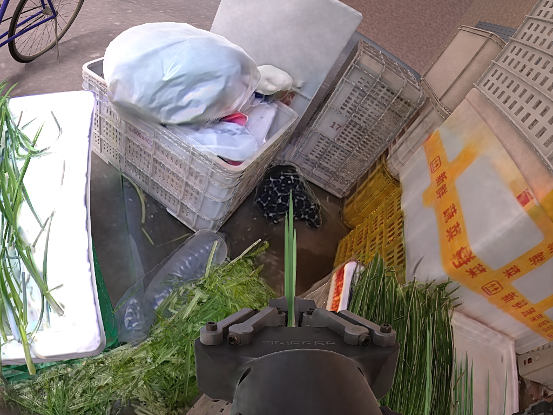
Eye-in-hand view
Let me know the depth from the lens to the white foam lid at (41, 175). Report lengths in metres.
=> 0.296 m
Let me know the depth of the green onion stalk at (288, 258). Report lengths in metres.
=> 0.245 m
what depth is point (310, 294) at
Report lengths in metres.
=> 0.485 m
